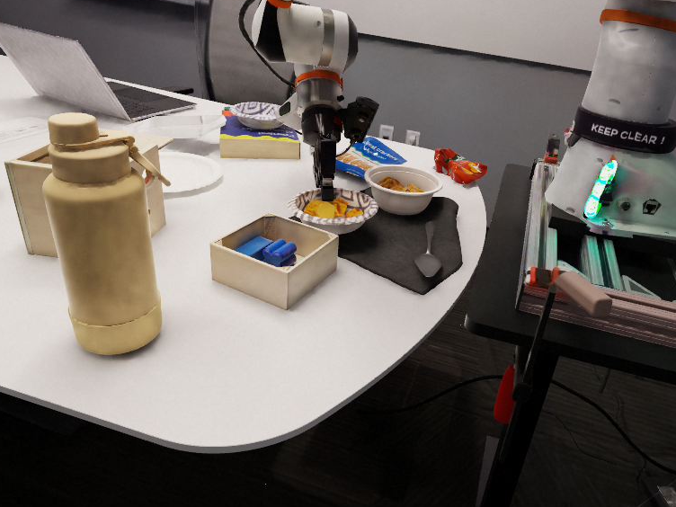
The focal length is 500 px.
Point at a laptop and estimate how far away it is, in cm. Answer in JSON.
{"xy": [42, 67], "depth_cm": 126.9}
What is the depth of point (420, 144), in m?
2.53
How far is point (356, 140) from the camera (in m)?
1.04
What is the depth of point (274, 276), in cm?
66.4
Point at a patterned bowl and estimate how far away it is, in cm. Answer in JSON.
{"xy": [351, 197], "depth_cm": 91.3}
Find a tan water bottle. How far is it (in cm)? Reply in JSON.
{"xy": [89, 253], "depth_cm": 50.4}
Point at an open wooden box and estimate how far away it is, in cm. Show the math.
Position in the image: (317, 262)
Endpoints: (213, 240), (326, 277)
Apparent size = sqrt((326 - 213)**2 + (277 - 240)**2) = 119 px
Actual size ~ 16.8 cm
Distance = focal length * actual size / apparent size = 500 * 16.8 / 119 = 70.6 cm
